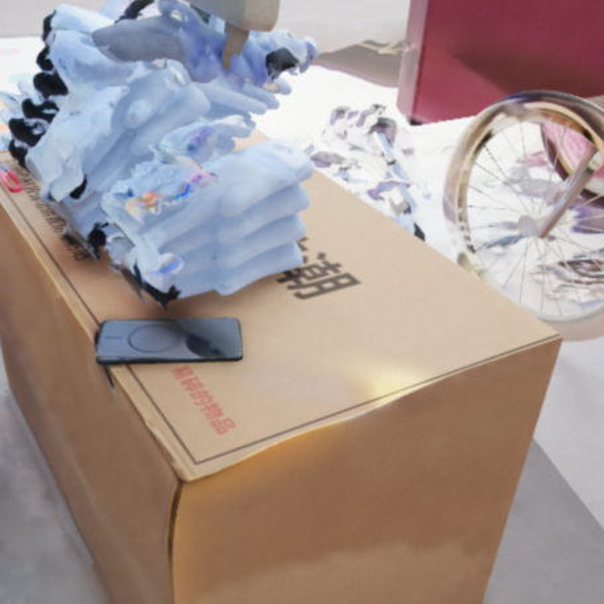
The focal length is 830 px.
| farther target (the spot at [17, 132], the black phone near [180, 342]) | spot at [17, 132] |
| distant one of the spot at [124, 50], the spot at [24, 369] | spot at [24, 369] |
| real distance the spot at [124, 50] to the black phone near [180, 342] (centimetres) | 30.1 |
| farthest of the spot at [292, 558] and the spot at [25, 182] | spot at [25, 182] |
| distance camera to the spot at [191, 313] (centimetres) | 93.2 |
